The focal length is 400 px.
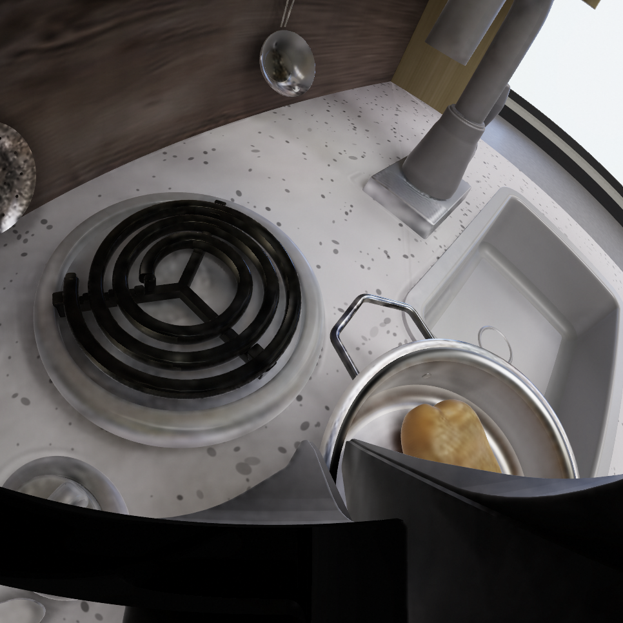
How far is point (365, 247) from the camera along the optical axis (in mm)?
235

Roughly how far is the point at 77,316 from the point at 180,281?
4.8 cm

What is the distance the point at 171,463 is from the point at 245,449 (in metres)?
0.03

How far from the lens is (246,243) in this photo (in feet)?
0.60

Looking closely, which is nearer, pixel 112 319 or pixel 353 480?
pixel 353 480

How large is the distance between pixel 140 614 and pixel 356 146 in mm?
326

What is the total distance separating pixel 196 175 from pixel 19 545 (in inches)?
9.41

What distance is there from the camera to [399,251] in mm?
243

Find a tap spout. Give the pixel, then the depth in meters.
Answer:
(530, 4), 0.156 meters

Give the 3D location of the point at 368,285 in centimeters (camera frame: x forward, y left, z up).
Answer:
(21.8, -3.1, 1.4)

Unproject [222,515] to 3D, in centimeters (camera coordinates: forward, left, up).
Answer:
(3.0, 0.7, -1.7)

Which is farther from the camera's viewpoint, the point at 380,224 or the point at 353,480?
the point at 380,224

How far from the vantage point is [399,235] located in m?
0.25

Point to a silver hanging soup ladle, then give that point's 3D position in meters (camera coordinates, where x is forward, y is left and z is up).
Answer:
(287, 77), at (0.249, 0.014, 0.164)

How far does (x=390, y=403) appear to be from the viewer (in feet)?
0.45

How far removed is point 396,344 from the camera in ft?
0.66

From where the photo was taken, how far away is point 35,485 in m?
0.10

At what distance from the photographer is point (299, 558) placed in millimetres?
81
